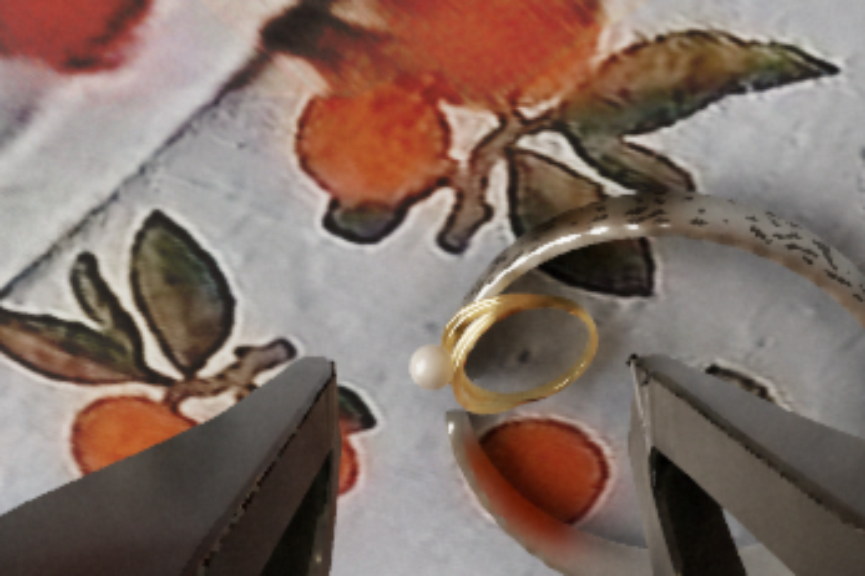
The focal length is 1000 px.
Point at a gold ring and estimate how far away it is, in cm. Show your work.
Location: (432, 372)
Edges: (414, 381), (592, 321)
Span in pixels = √((592 − 414)² + (381 − 321)²) = 188 px
Actual span ≈ 2.6 cm
Distance = focal length × actual span / span in pixels = 1000 × 2.6 / 188 = 13.8 cm
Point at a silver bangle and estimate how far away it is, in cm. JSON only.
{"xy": [502, 270], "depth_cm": 13.5}
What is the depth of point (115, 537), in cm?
6.4
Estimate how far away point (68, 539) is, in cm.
6.4
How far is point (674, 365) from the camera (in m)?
0.119
